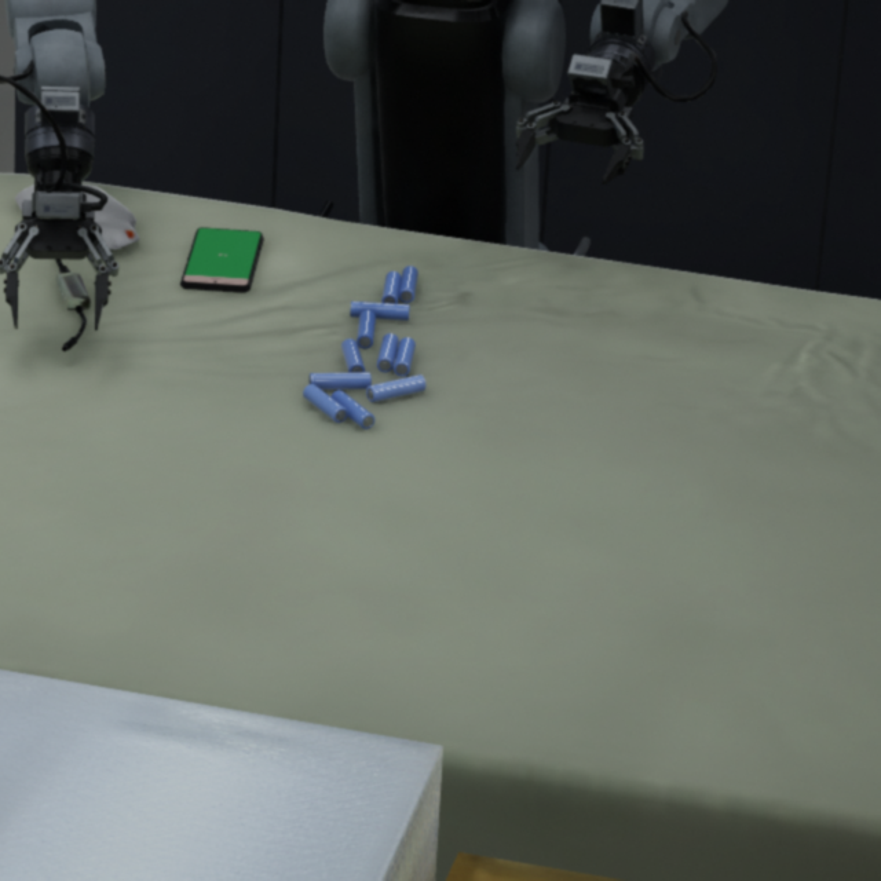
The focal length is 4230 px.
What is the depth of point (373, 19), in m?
5.024
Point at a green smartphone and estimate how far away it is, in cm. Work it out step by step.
Location: (236, 269)
Edge pixels: (187, 257), (257, 262)
Apparent span = √((257 - 187)² + (262 - 257)²) = 70 px
Actual span ≈ 8.0 cm
Distance = focal length × actual span / apparent span = 4230 × 8.0 / 70 = 483.4 cm
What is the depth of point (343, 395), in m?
4.462
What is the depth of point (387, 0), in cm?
497.4
